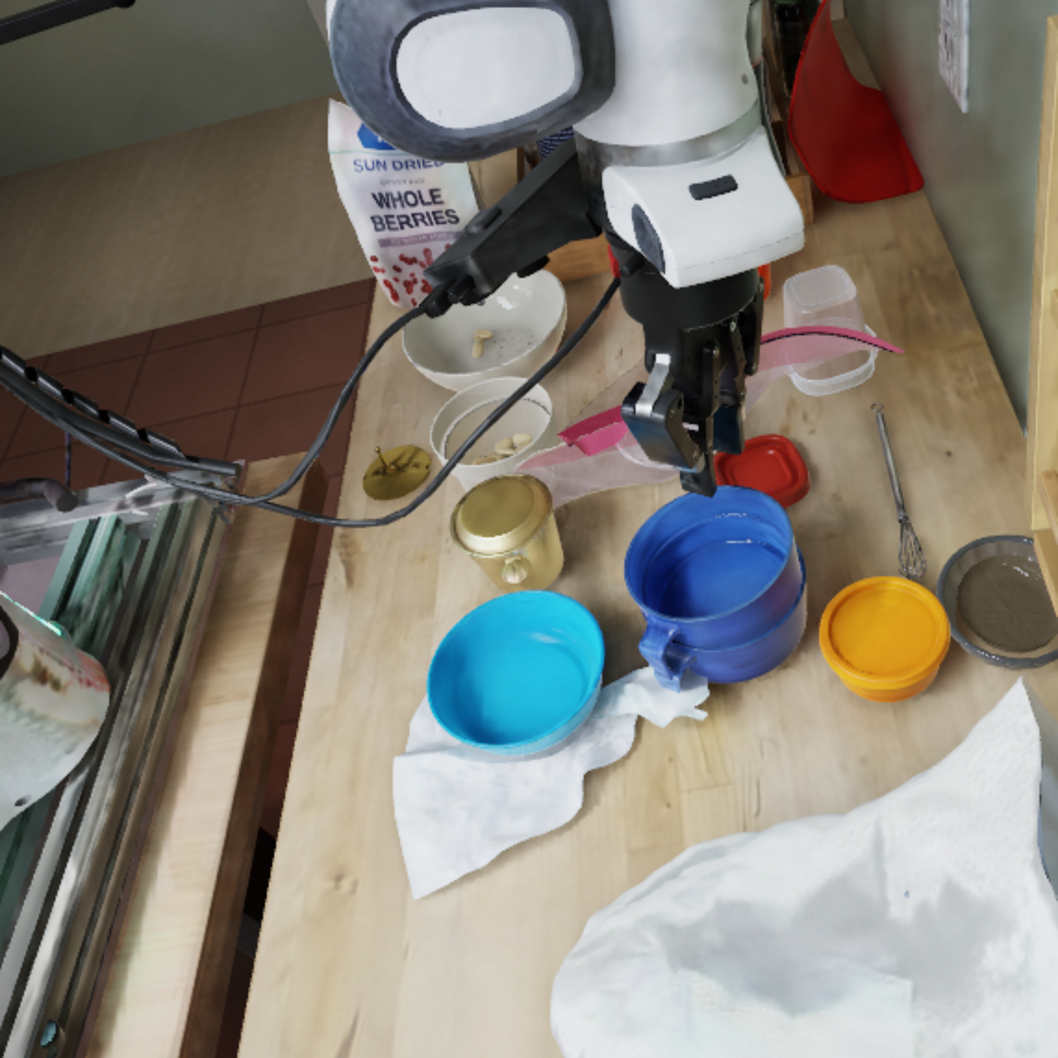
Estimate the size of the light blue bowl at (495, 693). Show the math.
Physical size ≈ 11.1 cm
Edge pixels: (428, 672), (601, 672)
Size in the image = 601 − 428 = 173 px
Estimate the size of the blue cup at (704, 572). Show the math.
Physical size ≈ 10.7 cm
Edge pixels: (639, 606), (792, 529)
Size in the image = √((792 − 639)² + (606 − 529)²) = 171 px
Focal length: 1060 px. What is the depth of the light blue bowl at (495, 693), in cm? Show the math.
Distance = focal length × physical size ÷ size in the image = 1060 × 11.1 ÷ 173 = 68.0 cm
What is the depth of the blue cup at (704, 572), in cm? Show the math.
Distance = focal length × physical size ÷ size in the image = 1060 × 10.7 ÷ 171 = 66.3 cm
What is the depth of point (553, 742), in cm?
64.6
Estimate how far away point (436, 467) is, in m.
0.858
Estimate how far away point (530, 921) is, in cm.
60.0
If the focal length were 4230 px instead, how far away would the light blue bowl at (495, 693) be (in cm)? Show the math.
Distance = focal length × physical size ÷ size in the image = 4230 × 11.1 ÷ 173 = 271.4 cm
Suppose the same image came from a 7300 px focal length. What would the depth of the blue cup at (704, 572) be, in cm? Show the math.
Distance = focal length × physical size ÷ size in the image = 7300 × 10.7 ÷ 171 = 456.8 cm
